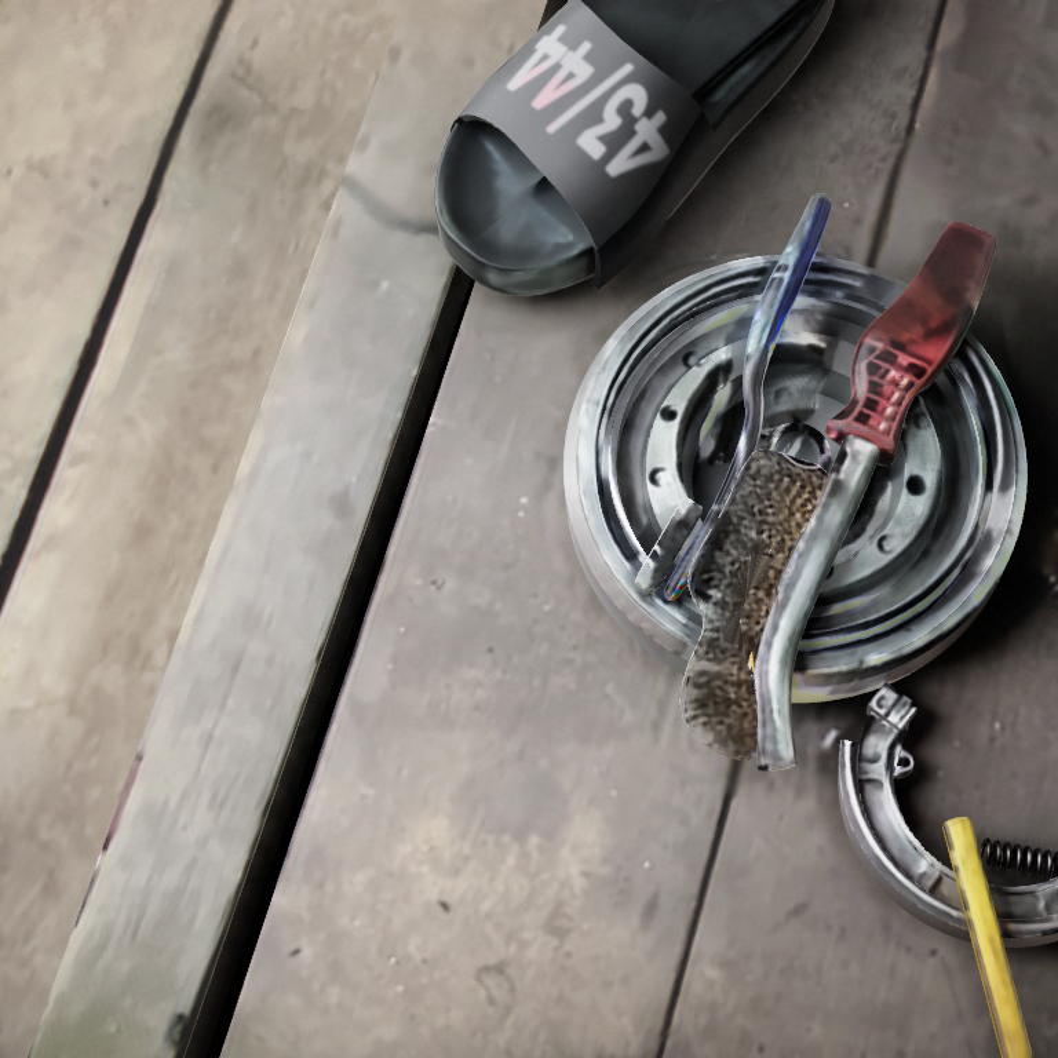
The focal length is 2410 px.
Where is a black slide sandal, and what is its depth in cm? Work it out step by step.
Pixel: (595, 181)
Edge pixels: (531, 36), (699, 178)
Apparent span = sqrt((699 - 531)^2 + (178 - 36)^2) = 220 px
Physical span: about 9.5 cm
Depth = focal length * physical span / apparent span = 2410 * 9.5 / 220 = 104.1 cm
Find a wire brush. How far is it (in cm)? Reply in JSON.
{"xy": [777, 544], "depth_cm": 95.3}
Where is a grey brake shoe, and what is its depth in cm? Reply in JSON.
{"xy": [879, 856], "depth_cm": 93.7}
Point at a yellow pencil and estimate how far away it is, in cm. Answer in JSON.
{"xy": [1018, 1040], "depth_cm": 91.4}
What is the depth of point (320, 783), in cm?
99.0
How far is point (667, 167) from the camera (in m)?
1.02
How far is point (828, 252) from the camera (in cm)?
105.2
